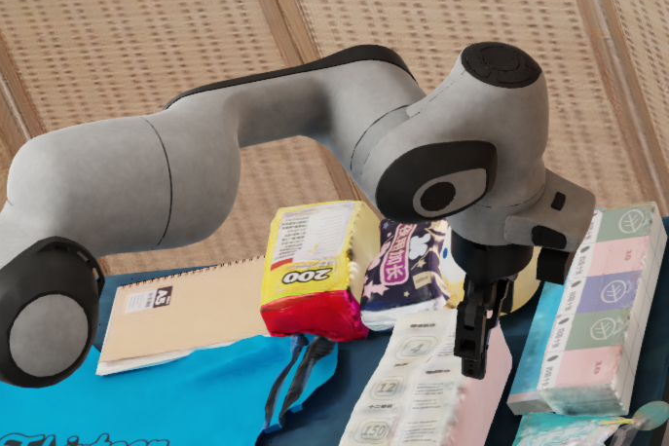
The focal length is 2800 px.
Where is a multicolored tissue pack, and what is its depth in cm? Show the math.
Location: (619, 313)
Edges: (562, 298), (648, 317)
Apparent span = √((648 − 562)² + (317 − 298)²) = 88 px
Actual span ≈ 8.7 cm
Distance from the camera = focal length × actual span / apparent span = 2800 × 8.7 / 88 = 276.8 cm
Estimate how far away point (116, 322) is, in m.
3.078
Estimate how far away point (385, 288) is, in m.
2.898
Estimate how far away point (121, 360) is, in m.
3.020
